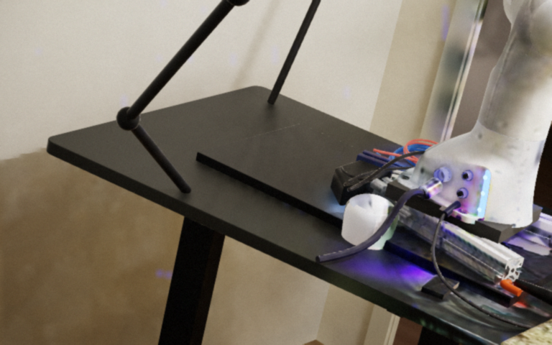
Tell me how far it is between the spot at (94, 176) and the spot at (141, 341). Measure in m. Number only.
0.48
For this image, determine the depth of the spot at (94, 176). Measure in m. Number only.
2.47
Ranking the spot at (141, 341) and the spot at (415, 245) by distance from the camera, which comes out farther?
spot at (141, 341)
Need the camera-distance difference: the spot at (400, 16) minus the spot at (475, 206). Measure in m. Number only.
0.99
